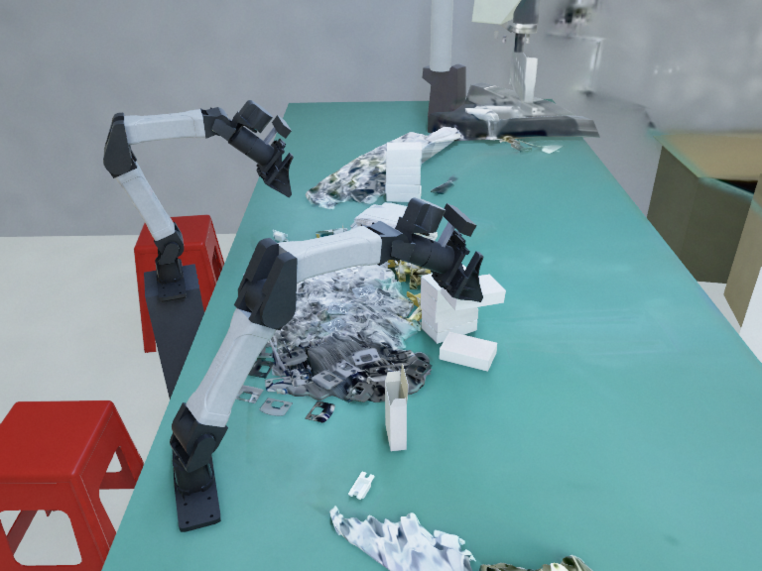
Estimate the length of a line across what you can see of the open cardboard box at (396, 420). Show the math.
Real size ≈ 14.9 cm
Edge pixels: (396, 371), (396, 451)
Size in the image = 451 - 371 = 80 px
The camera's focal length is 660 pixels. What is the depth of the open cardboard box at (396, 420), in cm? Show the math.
Distance = focal length * real size / size in the image = 660 * 14.9 / 80 = 122.9 cm
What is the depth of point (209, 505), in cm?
113.7
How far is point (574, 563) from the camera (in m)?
1.00
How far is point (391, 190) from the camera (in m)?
2.20
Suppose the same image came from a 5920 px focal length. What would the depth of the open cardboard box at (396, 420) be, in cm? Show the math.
Distance = focal length * real size / size in the image = 5920 * 14.9 / 80 = 1102.6 cm
